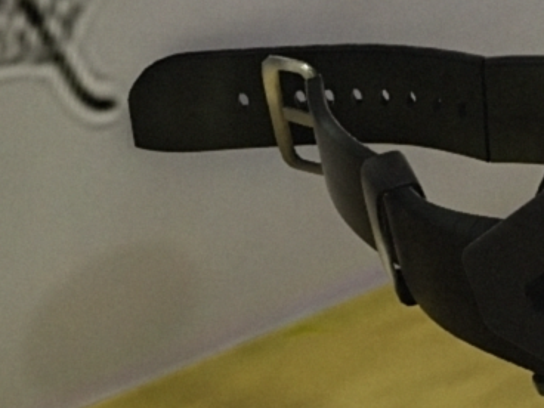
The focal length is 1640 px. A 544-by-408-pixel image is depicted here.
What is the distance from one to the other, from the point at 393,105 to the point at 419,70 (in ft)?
0.034

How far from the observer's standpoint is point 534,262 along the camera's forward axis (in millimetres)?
244

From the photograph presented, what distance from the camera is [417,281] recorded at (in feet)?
0.923

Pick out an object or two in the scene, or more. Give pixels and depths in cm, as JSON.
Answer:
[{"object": "black watch", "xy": [191, 117], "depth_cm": 33.3}]

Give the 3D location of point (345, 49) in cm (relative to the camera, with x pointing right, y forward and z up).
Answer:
(1.4, 32.2, 3.0)

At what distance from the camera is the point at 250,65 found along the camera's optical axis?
1.071 feet

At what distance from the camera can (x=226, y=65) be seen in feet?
1.073

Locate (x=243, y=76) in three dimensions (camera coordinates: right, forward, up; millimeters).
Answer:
(-6, 328, 26)

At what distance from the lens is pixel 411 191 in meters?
0.274

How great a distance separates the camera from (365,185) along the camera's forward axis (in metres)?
0.282

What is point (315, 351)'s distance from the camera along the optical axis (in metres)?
0.409

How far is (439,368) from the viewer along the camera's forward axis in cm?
40.8
